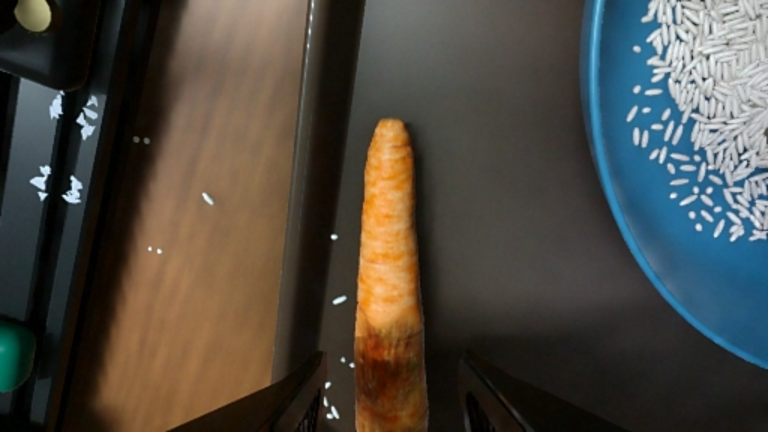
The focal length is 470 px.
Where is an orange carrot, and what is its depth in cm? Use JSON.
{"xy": [389, 327], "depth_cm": 15.8}
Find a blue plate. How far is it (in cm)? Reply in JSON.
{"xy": [699, 276], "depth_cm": 15.5}
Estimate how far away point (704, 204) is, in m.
0.165
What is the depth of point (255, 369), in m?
0.196
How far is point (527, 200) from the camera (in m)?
0.168
